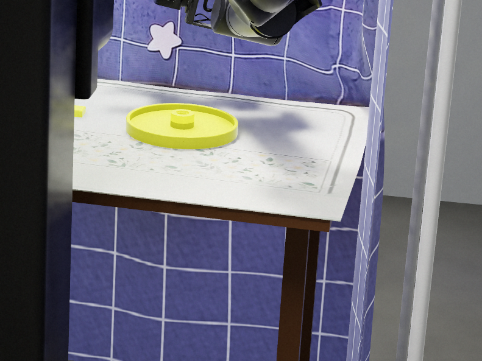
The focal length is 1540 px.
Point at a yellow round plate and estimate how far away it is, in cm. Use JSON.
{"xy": [189, 127], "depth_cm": 265.8}
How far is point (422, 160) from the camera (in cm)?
301.5
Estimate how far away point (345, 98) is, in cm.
289.7
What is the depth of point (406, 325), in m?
3.133
